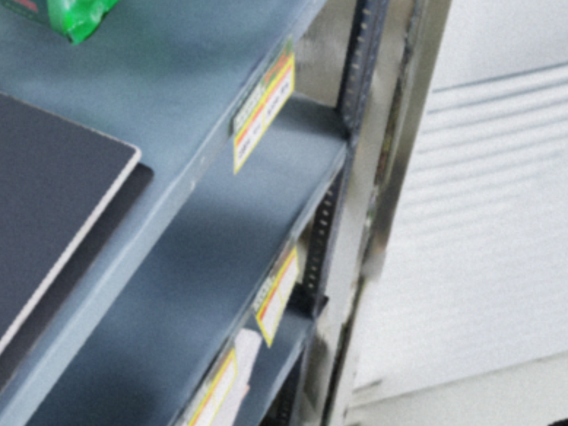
From the look of it, the price card seen at x=273, y=291 is 1368 mm from the camera.
As the crow flies, the price card seen at x=273, y=291 to the point at x=273, y=78 is 394 mm.
The point at x=67, y=152 lies at roughly 891 mm from the camera.
In camera coordinates, the point at x=273, y=78 has a depth of 1021 mm.
